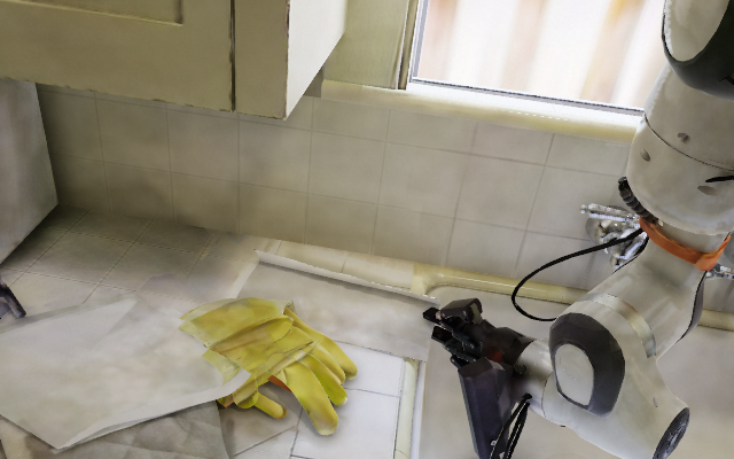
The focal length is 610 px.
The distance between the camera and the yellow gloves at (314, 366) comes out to 71.5 cm.
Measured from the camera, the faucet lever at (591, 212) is 80.2 cm away.
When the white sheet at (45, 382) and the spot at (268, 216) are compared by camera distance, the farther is the spot at (268, 216).
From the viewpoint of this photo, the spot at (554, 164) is 87.2 cm away.
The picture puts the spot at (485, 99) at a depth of 86.6 cm.
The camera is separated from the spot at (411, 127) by 87.1 cm.
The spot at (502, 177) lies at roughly 89.2 cm from the camera.
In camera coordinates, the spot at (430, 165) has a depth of 89.7 cm.
